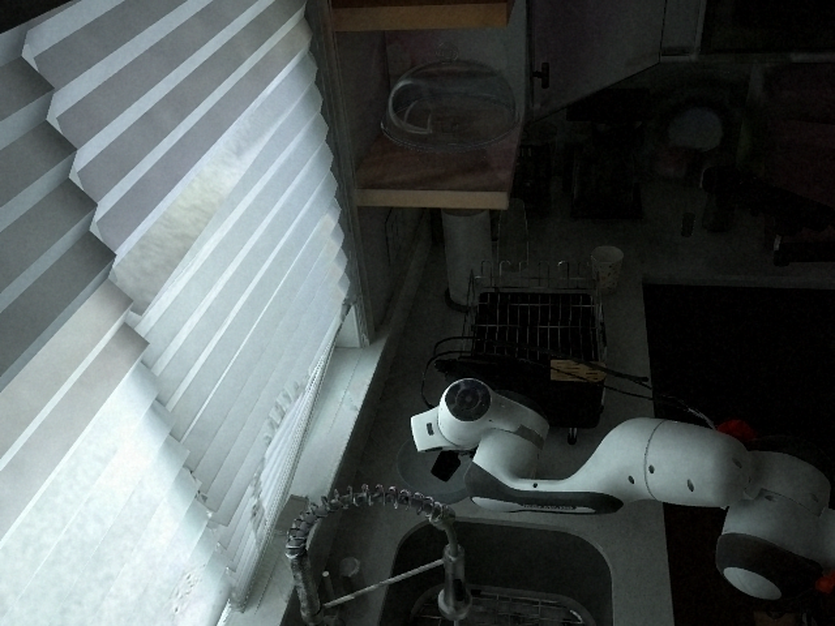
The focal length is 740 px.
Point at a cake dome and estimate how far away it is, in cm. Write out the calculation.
Position in the image: (454, 97)
Endpoints: (402, 76), (500, 134)
Size in pixels = √((500 − 402)² + (134 − 76)²) = 114 px
True size ≈ 23.3 cm
Distance from the camera = focal length × true size ÷ size in pixels = 740 × 23.3 ÷ 114 = 151.2 cm
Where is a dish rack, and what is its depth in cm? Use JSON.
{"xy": [561, 334], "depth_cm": 182.8}
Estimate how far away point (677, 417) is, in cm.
245.5
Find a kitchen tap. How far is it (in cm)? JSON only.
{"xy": [452, 605], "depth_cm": 110.7}
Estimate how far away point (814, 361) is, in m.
2.23
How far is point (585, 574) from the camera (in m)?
1.48
